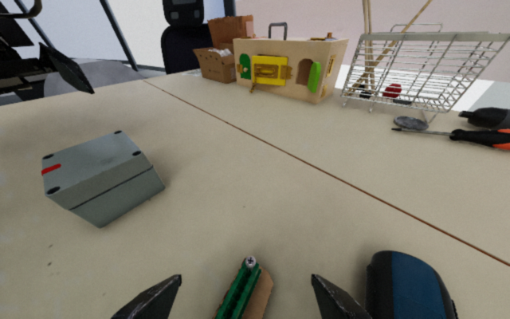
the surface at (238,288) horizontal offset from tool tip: Left: 0.8 cm
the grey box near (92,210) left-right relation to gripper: Left
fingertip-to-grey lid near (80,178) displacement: Left: 15.1 cm, then up: 4.0 cm, then forward: 5.9 cm
